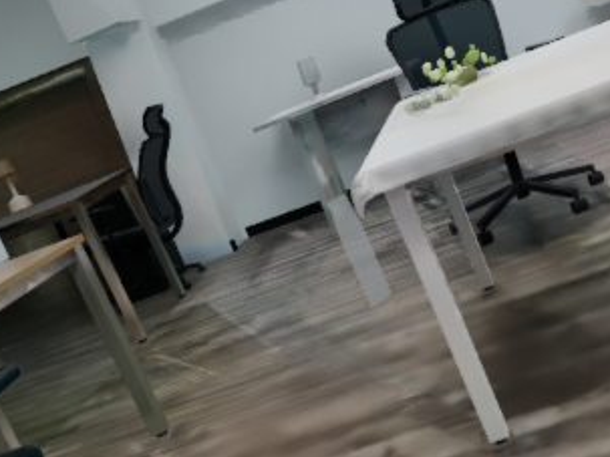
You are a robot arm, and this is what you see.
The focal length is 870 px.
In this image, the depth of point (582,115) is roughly 1.8 m.
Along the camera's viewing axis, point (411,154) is 1.9 m out.
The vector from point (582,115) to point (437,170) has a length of 0.3 m.
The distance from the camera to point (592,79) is 1.9 m.
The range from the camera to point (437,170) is 1.9 m.
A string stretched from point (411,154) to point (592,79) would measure 0.4 m.
